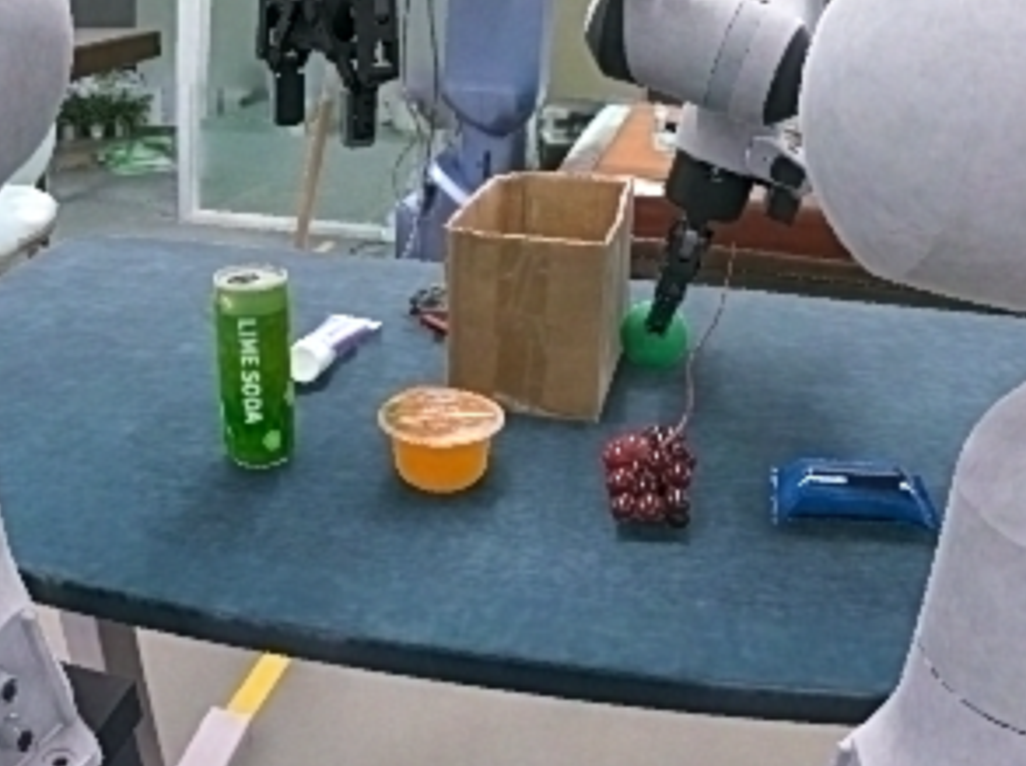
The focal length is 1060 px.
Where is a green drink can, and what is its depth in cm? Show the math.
Location: (246, 428)
Edges: (250, 265), (258, 468)
Apparent size = √((258 - 250)² + (468 - 265)²) = 203 px
Physical size ≈ 15.1 cm
Distance = focal length · physical size / apparent size = 1060 · 15.1 / 203 = 78.8 cm
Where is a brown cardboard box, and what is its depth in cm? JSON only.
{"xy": [569, 267], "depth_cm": 83.2}
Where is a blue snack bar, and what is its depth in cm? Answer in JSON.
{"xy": [835, 491], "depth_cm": 72.8}
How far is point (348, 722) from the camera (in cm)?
152.7
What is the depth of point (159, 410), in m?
0.84
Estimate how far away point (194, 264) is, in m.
1.20
